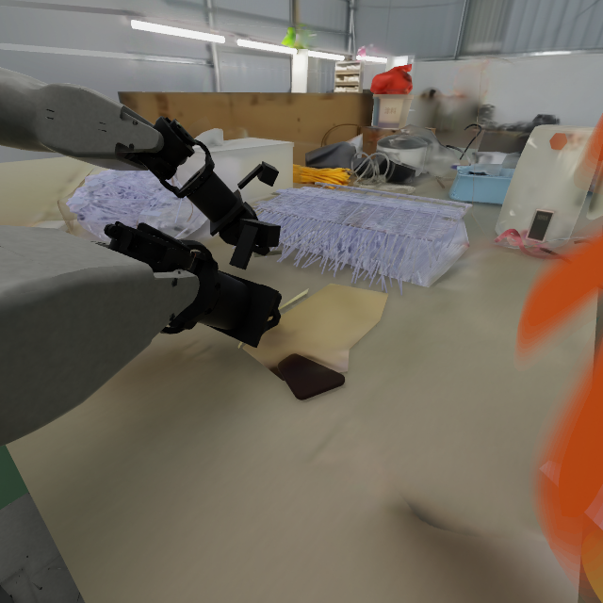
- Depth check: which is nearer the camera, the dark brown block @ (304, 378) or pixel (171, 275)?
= pixel (171, 275)
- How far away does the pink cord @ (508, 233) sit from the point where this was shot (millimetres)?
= 726
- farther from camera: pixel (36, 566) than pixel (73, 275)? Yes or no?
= Yes.
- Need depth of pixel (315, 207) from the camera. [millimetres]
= 753
